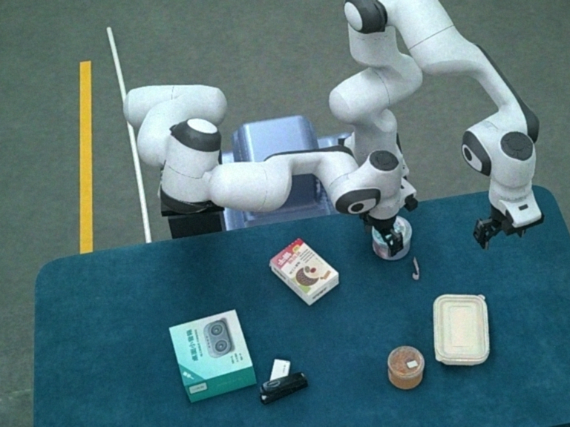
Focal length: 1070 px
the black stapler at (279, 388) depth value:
250 centimeters
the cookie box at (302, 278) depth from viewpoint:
270 centimeters
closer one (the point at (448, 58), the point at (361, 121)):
the point at (448, 58)
